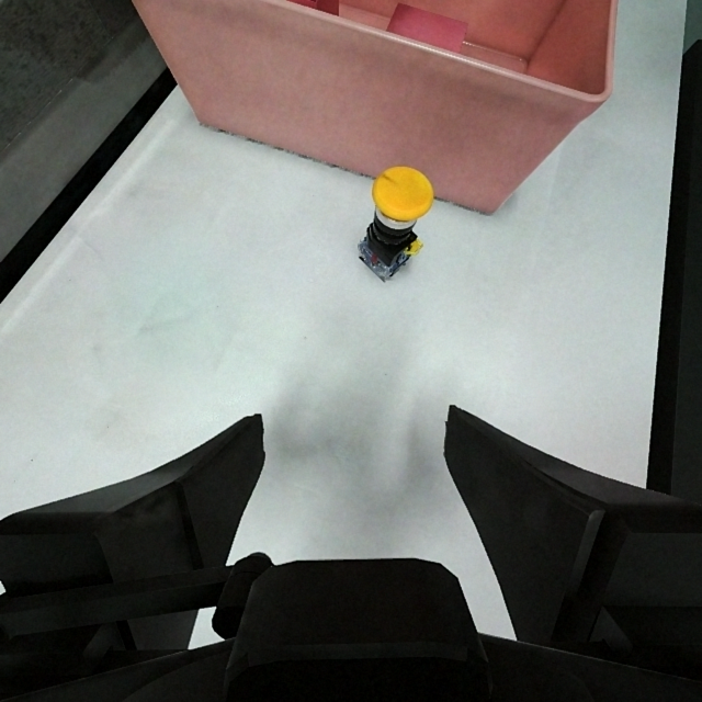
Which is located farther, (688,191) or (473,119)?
(688,191)

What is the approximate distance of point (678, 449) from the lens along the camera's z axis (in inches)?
8.36

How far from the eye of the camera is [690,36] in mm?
512

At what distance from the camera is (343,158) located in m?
0.243

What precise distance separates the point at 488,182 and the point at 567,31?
149mm

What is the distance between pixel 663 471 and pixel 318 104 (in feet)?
1.277

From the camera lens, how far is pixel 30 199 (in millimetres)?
207

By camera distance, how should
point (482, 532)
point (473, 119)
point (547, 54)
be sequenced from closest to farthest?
point (482, 532)
point (473, 119)
point (547, 54)

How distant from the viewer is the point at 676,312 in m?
0.249

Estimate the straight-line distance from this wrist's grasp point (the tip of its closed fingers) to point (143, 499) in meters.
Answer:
0.077

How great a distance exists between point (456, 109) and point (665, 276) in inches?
10.83

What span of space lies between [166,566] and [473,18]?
1.601 ft

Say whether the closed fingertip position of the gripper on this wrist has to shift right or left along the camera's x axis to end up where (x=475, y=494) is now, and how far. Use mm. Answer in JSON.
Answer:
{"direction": "right", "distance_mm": 42}

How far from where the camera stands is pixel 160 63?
0.845 feet

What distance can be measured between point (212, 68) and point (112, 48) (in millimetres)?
98

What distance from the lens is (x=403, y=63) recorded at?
0.163 m

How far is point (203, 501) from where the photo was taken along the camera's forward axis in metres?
0.073

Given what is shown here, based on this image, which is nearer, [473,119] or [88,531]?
[88,531]

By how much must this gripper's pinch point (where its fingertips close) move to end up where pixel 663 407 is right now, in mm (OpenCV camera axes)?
(264, 14, 111)

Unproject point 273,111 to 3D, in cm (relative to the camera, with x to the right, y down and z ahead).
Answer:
(-6.3, -19.5, 22.1)

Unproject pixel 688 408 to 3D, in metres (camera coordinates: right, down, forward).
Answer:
(0.275, 0.047, 0.221)

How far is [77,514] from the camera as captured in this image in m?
0.047

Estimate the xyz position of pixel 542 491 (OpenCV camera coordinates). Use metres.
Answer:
(0.043, 0.031, 0.060)

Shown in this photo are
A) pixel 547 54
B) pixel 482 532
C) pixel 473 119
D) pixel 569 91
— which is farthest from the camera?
pixel 547 54

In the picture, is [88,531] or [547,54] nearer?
[88,531]

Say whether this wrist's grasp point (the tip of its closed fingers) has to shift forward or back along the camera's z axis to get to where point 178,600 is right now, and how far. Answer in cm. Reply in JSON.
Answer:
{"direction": "back", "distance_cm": 7.8}

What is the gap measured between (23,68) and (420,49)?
0.800 feet
